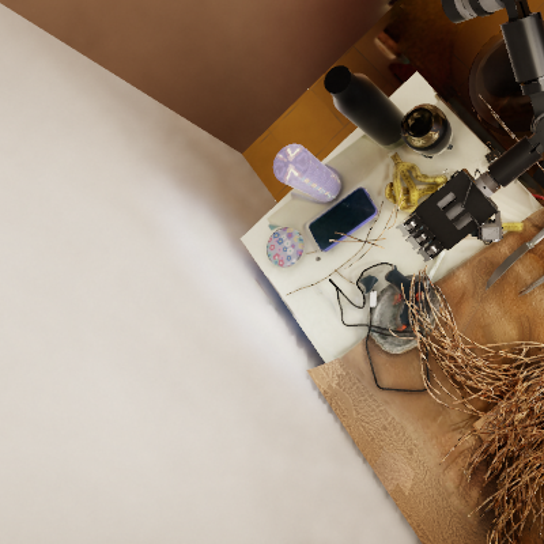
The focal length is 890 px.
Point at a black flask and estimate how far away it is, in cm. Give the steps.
Location: (373, 110)
Edge pixels: (352, 122), (382, 92)
Size in pixels = √((382 - 352)² + (122 - 92)²) = 42 px
Actual size ≈ 8.6 cm
Depth = focal length × actual size / size in pixels = 890 × 8.6 / 42 = 182.2 cm
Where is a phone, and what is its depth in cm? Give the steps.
Location: (355, 208)
Edge pixels: (315, 239), (372, 198)
Size in pixels = √((372 - 315)² + (239 - 198)²) = 70 px
Actual size ≈ 15.9 cm
Depth = focal length × actual size / size in pixels = 890 × 15.9 / 70 = 202.2 cm
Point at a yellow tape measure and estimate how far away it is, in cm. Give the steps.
Location: (411, 191)
Edge pixels: (400, 209), (418, 168)
Size in pixels = √((418 - 400)² + (209 - 168)²) = 45 px
Actual size ≈ 10.1 cm
Depth = focal length × actual size / size in pixels = 890 × 10.1 / 45 = 199.8 cm
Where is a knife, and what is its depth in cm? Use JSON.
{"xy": [505, 263], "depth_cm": 179.8}
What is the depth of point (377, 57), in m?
2.864
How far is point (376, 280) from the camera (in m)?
1.918
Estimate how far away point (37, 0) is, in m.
2.149
